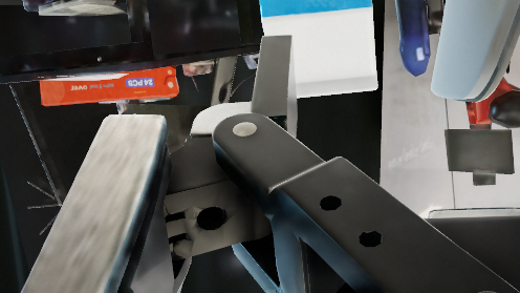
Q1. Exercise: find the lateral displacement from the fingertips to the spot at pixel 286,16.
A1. Probably 4 cm to the left.

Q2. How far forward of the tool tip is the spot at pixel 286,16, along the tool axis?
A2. 6 cm ahead.

